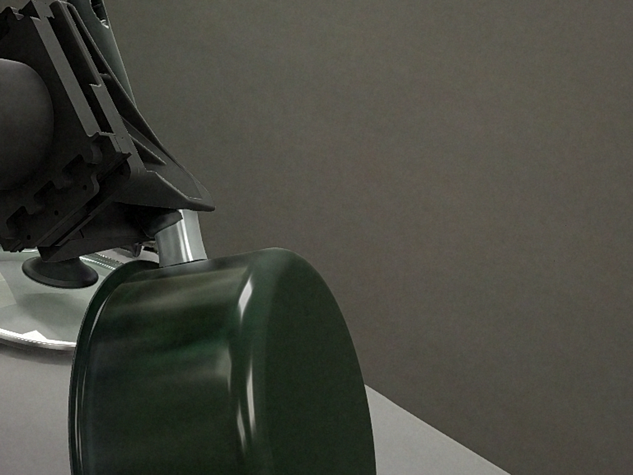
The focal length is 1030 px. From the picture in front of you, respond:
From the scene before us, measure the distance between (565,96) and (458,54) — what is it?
14.3 centimetres

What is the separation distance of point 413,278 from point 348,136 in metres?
0.198

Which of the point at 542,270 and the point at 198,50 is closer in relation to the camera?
the point at 542,270

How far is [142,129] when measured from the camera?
49.9 centimetres

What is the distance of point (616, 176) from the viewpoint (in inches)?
42.25

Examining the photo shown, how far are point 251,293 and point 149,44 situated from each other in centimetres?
113.3

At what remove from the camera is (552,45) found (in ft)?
3.628

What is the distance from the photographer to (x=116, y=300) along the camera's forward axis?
468mm

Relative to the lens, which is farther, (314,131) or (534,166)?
(314,131)

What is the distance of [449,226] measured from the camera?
1.209 meters

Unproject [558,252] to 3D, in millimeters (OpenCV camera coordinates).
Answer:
(265, 17, 1123)

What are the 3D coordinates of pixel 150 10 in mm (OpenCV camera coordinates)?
(-243, -332, 1502)

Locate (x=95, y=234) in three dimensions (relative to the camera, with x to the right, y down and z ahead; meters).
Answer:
(-0.104, -0.001, 0.482)

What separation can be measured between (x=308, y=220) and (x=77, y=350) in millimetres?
911

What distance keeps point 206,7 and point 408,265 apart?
1.565ft

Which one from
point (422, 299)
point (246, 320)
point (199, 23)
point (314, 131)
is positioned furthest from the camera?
point (199, 23)

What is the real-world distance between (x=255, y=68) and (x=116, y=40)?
0.949 ft

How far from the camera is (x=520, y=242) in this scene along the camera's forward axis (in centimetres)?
115.2

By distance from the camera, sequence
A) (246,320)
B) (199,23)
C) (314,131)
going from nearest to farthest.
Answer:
(246,320), (314,131), (199,23)

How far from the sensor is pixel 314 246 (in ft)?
4.409

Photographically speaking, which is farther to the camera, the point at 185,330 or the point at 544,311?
the point at 544,311

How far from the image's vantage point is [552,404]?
114.5 cm

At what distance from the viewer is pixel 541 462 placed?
1.160 meters
